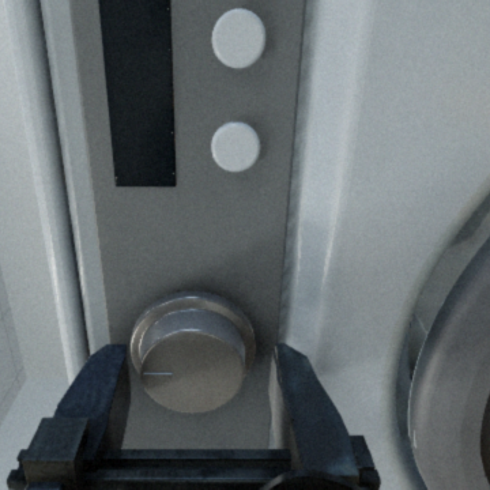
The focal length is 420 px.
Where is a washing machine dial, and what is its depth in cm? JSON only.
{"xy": [173, 358], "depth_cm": 15.0}
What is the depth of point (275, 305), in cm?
16.4
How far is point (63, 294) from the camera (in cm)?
16.1
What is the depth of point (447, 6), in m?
0.110
